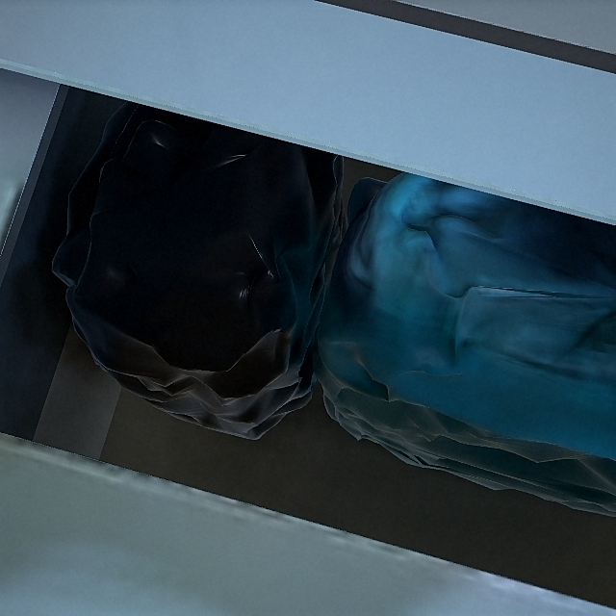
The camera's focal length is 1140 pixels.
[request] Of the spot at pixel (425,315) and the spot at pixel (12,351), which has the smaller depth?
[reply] The spot at pixel (425,315) is nearer the lens.
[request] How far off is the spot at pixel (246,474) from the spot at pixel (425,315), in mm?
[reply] That's roughly 658 millimetres.
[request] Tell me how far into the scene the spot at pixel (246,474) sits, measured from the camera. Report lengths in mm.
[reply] Depth: 1340 millimetres.
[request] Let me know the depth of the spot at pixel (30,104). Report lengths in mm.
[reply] 684 millimetres.
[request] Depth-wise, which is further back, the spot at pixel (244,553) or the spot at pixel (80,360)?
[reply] That would be the spot at pixel (80,360).
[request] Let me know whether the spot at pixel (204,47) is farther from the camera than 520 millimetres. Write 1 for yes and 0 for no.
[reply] 1
